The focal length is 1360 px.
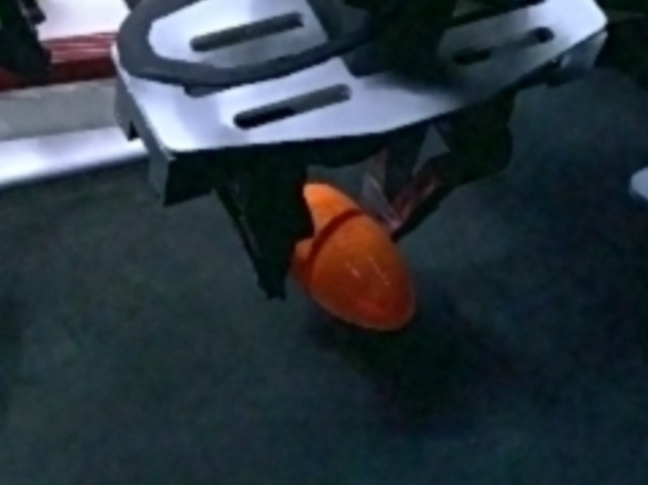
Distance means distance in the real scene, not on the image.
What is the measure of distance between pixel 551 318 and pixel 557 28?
0.126 meters

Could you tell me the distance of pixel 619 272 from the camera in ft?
1.704

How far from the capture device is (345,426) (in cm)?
45.6

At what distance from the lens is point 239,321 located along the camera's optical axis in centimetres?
50.9

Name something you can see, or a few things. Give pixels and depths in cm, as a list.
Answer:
- orange carrot (380,299): 44.6 cm

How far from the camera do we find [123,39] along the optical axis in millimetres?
359

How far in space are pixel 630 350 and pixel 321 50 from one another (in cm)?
19.2

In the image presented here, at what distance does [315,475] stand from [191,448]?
0.144ft

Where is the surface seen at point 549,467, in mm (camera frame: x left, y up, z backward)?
(-72, -72, -434)

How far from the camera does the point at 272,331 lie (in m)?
0.502

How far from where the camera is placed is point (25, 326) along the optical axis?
20.23 inches

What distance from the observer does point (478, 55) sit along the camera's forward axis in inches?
16.76

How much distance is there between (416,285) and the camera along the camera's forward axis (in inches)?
20.48

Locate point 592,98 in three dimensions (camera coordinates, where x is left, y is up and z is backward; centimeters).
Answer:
(-12.7, 6.8, -63.6)
